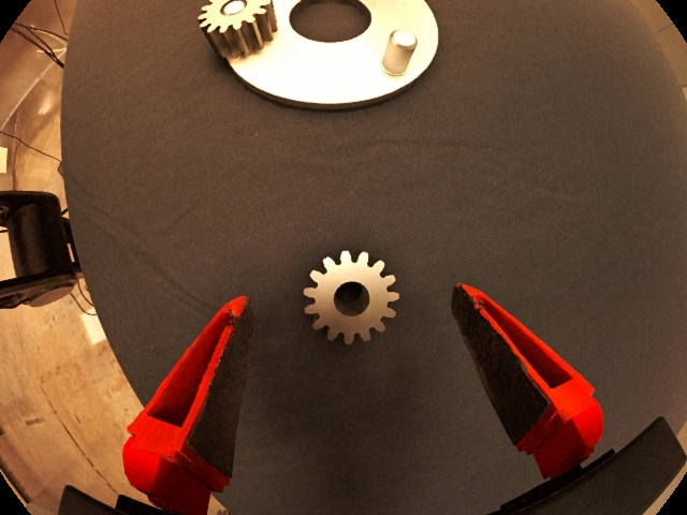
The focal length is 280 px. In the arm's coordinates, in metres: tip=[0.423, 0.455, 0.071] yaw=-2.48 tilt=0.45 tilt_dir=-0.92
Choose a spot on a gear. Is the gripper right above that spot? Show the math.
Gear: pixel (359, 310)
Spot straight below the gripper: (346, 291)
Offset right in the image: about 0.005 m
Offset up in the image: about -0.005 m
Image right, in the arm's axes = (cos(yaw), sin(yaw)) = (cos(-2.48), sin(-2.48)) = (-0.789, -0.614)
Image up, in the arm's axes = (-sin(yaw), cos(yaw)) = (0.614, -0.789)
Move = offset right * image right + offset up * image up = 0.005 * (-0.789, -0.614) + (-0.005) * (0.614, -0.789) = (-0.007, 0.001) m
New position = tip + move = (0.423, 0.455) + (-0.007, 0.001) = (0.416, 0.456) m
Length of the move = sqrt((-0.007)^2 + 0.001^2) = 0.007 m
Lined up (within 0.02 m)? 0.007 < 0.02, so yes
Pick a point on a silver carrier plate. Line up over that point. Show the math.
Silver carrier plate: pixel (330, 76)
Spot straight below the gripper: (346, 291)
Offset right in the image: about -0.004 m
Offset up in the image: about 0.117 m
Image right, in the arm's axes = (cos(yaw), sin(yaw)) = (cos(-2.48), sin(-2.48)) = (-0.789, -0.614)
Image up, in the arm's axes = (-sin(yaw), cos(yaw)) = (0.614, -0.789)
Move = offset right * image right + offset up * image up = -0.004 * (-0.789, -0.614) + 0.117 * (0.614, -0.789) = (0.075, -0.090) m
New position = tip + move = (0.423, 0.455) + (0.075, -0.090) = (0.498, 0.365) m
Length of the move = sqrt(0.075^2 + (-0.090)^2) = 0.117 m
Lined up to begin with (within 0.02 m)? 0.117 >= 0.02, so no
